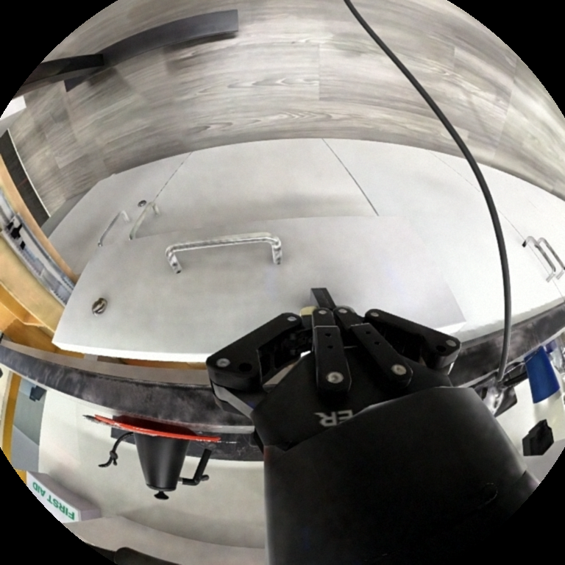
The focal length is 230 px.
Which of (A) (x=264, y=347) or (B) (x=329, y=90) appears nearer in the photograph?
(A) (x=264, y=347)

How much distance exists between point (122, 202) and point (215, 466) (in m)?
0.85

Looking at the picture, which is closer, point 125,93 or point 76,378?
point 76,378

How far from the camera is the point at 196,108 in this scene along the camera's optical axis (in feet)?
1.95

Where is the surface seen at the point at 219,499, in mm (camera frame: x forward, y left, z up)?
(477, 208, -720)

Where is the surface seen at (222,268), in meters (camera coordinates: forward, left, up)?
(0.210, 0.057, 0.013)

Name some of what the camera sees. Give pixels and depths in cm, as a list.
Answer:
- black kettle (169, 460): 33.9 cm
- cable (502, 369): 14.4 cm

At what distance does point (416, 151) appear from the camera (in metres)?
0.61

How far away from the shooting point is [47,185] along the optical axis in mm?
636

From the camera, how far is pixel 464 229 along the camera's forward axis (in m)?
0.32

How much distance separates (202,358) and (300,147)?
24.53 inches

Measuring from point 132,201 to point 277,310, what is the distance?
0.51 meters

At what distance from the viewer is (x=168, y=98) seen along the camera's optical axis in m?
0.54

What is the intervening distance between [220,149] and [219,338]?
2.181ft

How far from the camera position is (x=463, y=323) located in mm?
157

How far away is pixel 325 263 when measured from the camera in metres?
0.21

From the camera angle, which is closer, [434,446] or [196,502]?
[434,446]

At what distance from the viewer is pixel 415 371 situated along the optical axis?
78 mm
